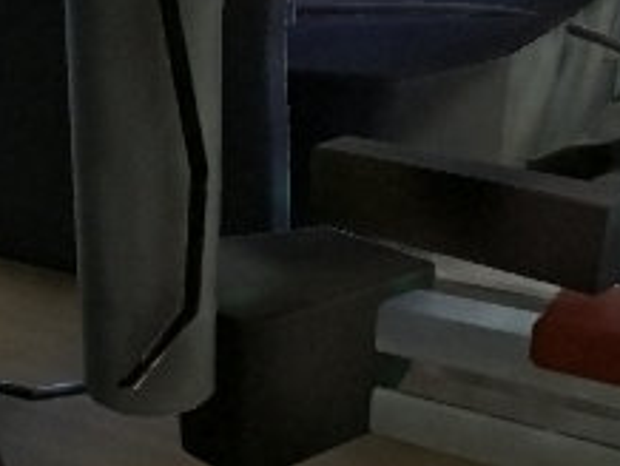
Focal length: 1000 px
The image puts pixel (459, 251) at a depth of 23.6 cm.
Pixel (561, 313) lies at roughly 22.2 cm from the camera.
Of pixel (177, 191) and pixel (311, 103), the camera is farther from pixel (311, 103).
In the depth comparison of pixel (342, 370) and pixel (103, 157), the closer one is pixel (103, 157).
